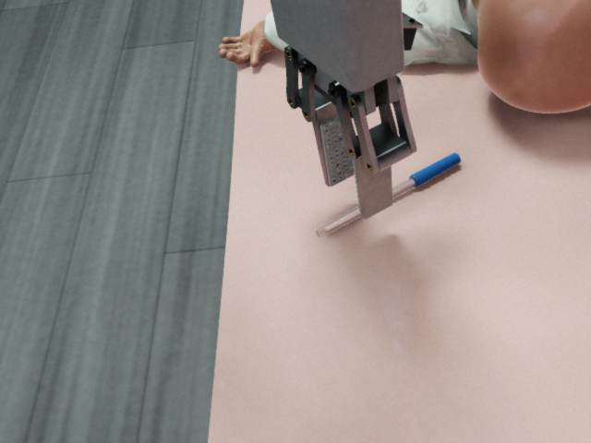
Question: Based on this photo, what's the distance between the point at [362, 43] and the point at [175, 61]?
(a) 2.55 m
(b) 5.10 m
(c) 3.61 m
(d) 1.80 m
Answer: d

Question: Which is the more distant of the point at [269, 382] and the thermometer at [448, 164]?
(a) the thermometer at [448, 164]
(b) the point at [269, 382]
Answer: a

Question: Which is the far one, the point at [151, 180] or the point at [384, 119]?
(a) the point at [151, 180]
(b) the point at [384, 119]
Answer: a

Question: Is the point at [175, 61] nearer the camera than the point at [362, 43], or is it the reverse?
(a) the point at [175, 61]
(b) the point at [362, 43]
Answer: b

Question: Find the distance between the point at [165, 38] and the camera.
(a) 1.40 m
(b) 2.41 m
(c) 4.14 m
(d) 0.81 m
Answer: b

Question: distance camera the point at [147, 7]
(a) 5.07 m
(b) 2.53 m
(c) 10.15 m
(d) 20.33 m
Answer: b

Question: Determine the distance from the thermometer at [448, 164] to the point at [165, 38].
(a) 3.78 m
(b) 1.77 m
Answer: b

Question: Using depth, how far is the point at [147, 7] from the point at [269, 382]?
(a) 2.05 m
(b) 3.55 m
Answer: a

